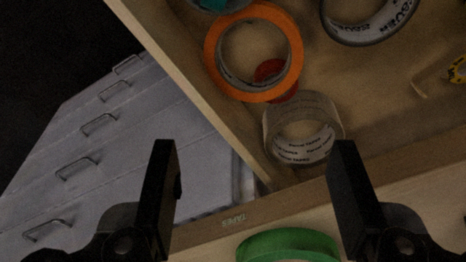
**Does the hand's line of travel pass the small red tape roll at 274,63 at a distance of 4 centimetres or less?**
No.

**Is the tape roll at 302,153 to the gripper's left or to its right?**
It's right for the tape roll at 302,153.

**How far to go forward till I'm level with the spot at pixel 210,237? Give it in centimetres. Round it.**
Roughly 9 centimetres.

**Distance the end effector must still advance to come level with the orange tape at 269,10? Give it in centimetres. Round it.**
Roughly 21 centimetres.

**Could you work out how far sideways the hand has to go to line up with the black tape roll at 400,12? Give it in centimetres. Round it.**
Approximately 15 centimetres right.

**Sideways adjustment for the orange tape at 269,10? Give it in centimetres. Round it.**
My estimate is 3 centimetres right.

